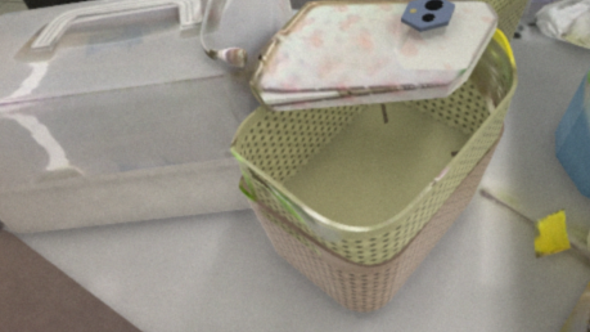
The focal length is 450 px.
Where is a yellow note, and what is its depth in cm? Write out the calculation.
Location: (553, 230)
Opposite edges: (535, 235), (566, 231)
Size in pixels = √((566 − 535)² + (235 − 231)²) = 31 px
True size ≈ 2.3 cm
Depth = focal length × true size ÷ size in pixels = 450 × 2.3 ÷ 31 = 33.4 cm
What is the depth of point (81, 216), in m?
0.354
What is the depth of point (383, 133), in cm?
33.4
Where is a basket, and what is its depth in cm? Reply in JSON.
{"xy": [375, 282], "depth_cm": 25.0}
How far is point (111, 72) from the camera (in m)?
0.292
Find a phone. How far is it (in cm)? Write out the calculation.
Location: (306, 55)
Opposite edges: (258, 58), (490, 39)
Size in pixels = √((490 − 258)² + (58 − 39)²) = 233 px
True size ≈ 12.8 cm
Depth = focal length × true size ÷ size in pixels = 450 × 12.8 ÷ 233 = 24.7 cm
